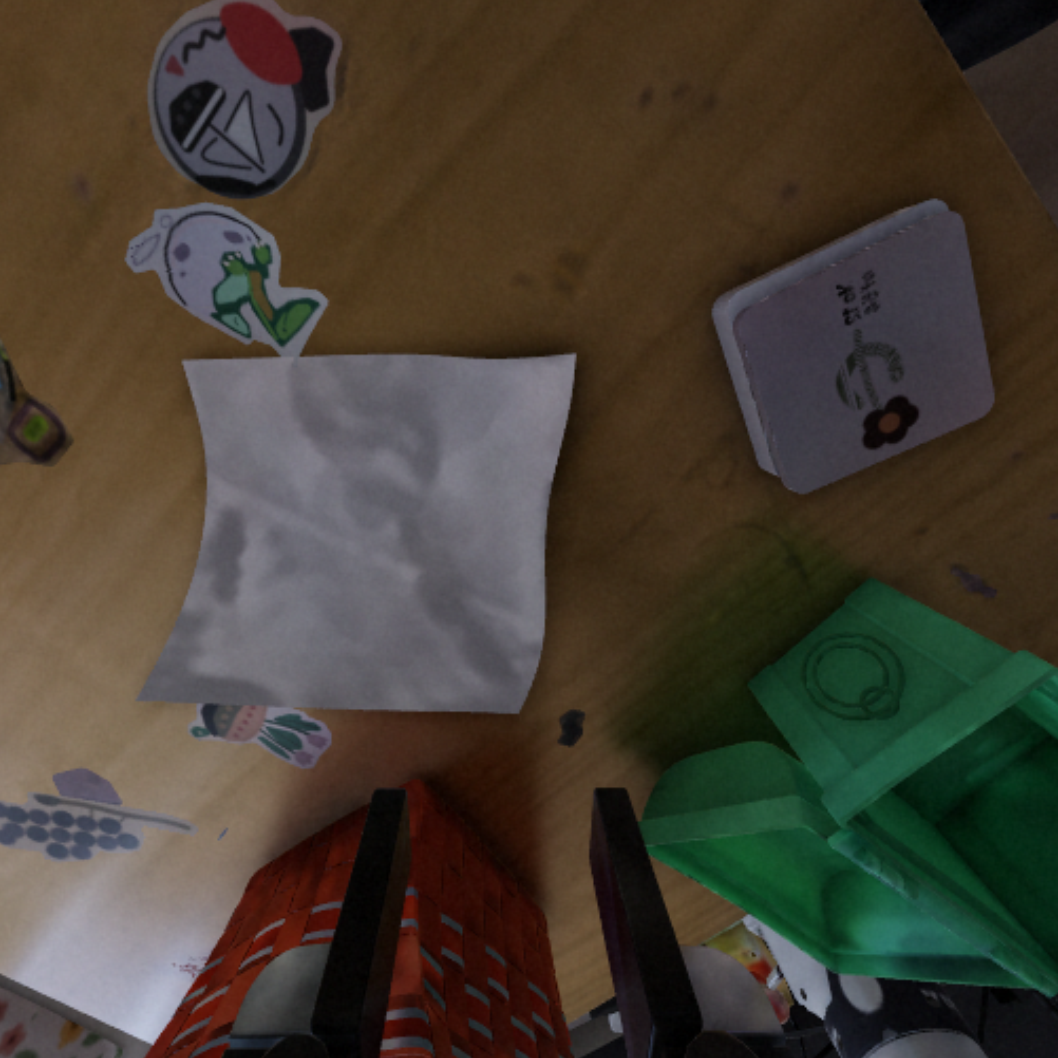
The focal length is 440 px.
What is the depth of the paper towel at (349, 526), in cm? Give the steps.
True span ≈ 13.4 cm
Opposite edges: (204, 520), (544, 535)
Span in pixels = √((544 − 204)² + (535 − 520)²) = 340 px
Depth = focal length × true span / span in pixels = 440 × 13.4 / 340 = 17.3 cm
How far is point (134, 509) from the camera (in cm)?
17.3
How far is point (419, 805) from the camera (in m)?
0.196
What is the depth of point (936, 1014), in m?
0.394
